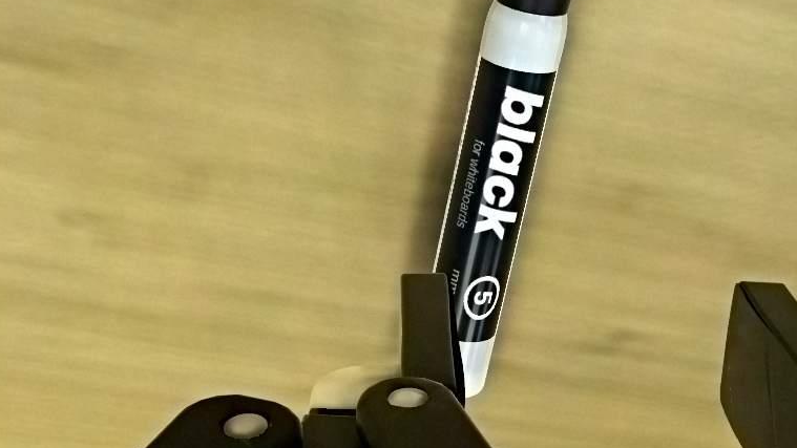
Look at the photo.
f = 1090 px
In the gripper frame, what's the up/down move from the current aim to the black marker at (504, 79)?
Offset is 24 millimeters up.
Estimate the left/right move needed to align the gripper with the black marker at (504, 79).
I'd say 7 millimeters to the left.
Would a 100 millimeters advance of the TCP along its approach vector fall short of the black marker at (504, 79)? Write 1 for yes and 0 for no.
0
